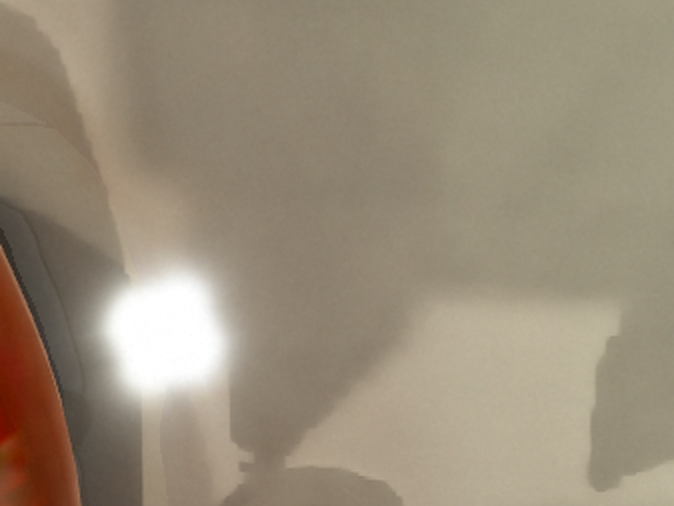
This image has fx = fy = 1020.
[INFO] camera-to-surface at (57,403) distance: 10 centimetres.
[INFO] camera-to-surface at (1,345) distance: 9 centimetres.
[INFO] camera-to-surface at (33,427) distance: 9 centimetres.
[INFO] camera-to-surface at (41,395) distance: 9 centimetres.
